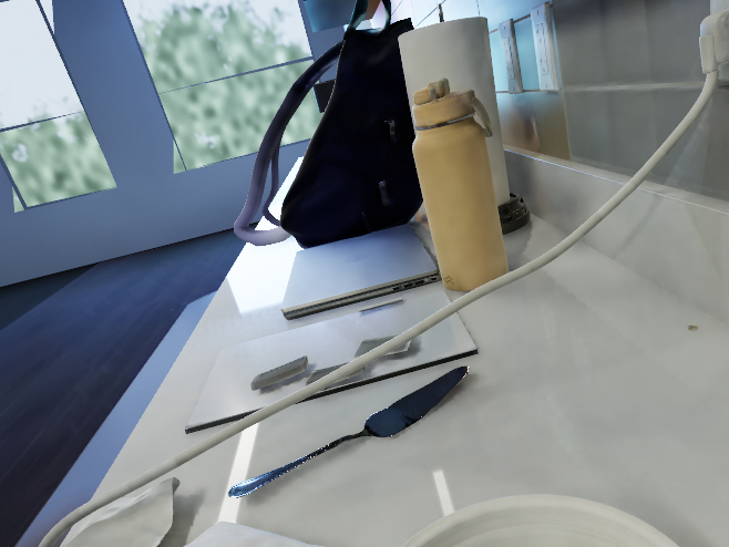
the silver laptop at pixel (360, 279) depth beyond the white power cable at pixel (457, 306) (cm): 40
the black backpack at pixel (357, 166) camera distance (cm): 109
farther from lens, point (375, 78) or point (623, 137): point (375, 78)
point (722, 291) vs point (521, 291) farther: point (521, 291)
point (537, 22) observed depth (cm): 84
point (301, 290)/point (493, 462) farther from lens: point (301, 290)
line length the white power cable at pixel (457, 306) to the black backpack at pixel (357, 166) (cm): 68
